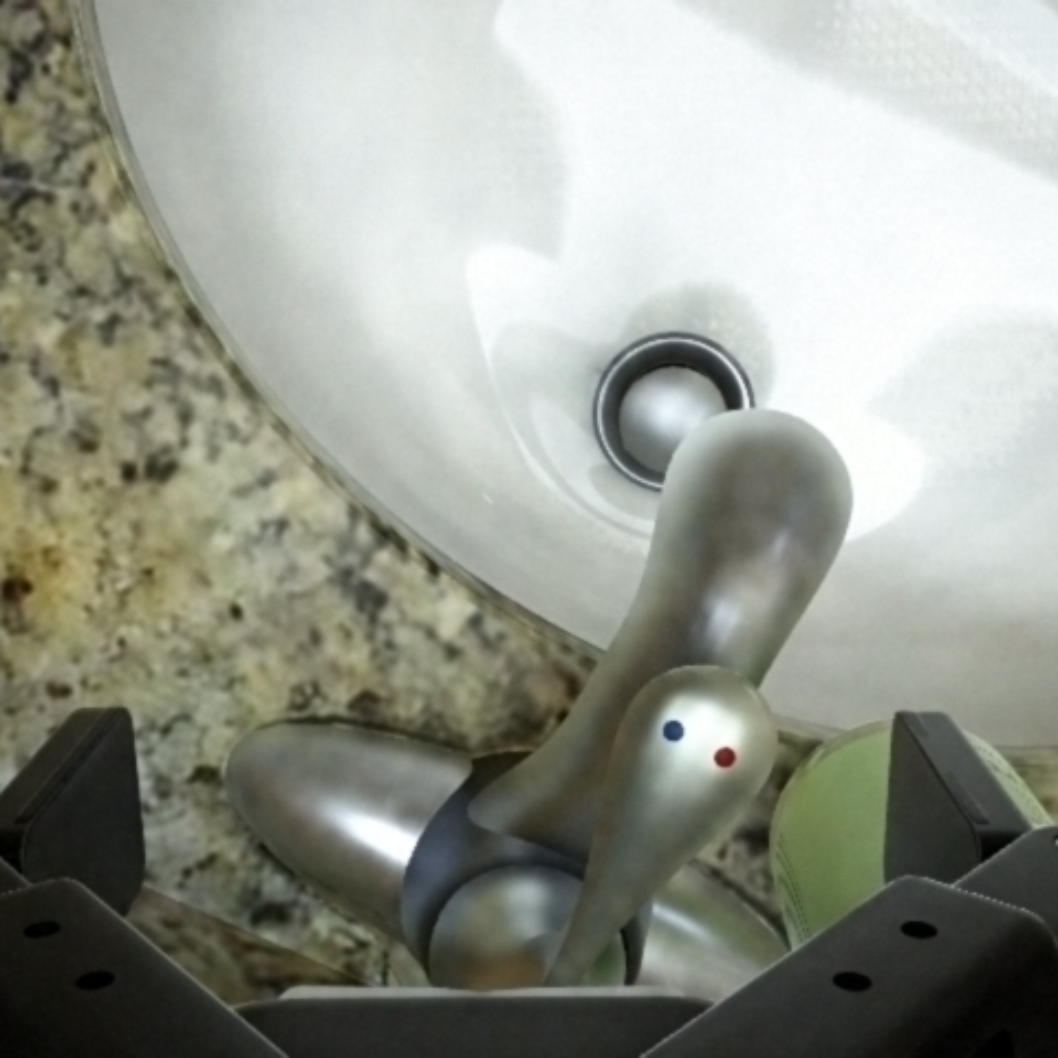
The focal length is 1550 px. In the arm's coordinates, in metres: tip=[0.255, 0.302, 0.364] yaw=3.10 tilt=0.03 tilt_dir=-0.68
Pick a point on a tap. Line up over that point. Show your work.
Tap: at (739, 519)
Where the gripper would land: (567, 400)
Offset right in the picture ≈ 0.038 m
Offset up in the picture ≈ 0.005 m (as if seen from straight overhead; perspective puts the point's pixel below the landing spot)
Picture right, in the arm's axes = (cos(yaw), sin(yaw)) = (cos(3.10), sin(3.10)) = (-0.999, 0.042)
Picture up, in the arm's axes = (-sin(yaw), cos(yaw)) = (-0.042, -0.999)
Move = offset right × picture right + offset up × picture up = 0.038 × (-0.999, 0.042) + 0.005 × (-0.042, -0.999) = (-0.038, -0.003) m
Target = tip + move = (0.255, 0.302) + (-0.038, -0.003) = (0.217, 0.299) m
Distance to move = √((-0.038)² + (-0.003)²) = 0.038 m
Lined up to begin with (within 0.02 m)? 0.038 ≥ 0.02, so no
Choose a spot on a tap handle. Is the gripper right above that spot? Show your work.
Tap handle: at (651, 803)
Where the gripper would land: (567, 400)
Offset right in the picture ≈ 0.020 m
Offset up in the picture ≈ -0.037 m
Picture right, in the arm's axes = (cos(yaw), sin(yaw)) = (cos(3.10), sin(3.10)) = (-0.999, 0.042)
Picture up, in the arm's axes = (-sin(yaw), cos(yaw)) = (-0.042, -0.999)
Move = offset right × picture right + offset up × picture up = 0.020 × (-0.999, 0.042) + (-0.037) × (-0.042, -0.999) = (-0.018, 0.038) m
Target = tip + move = (0.255, 0.302) + (-0.018, 0.038) = (0.237, 0.340) m
Distance to move = √((-0.018)² + 0.038²) = 0.042 m
Lined up (within 0.02 m)? 0.042 ≥ 0.02, so no
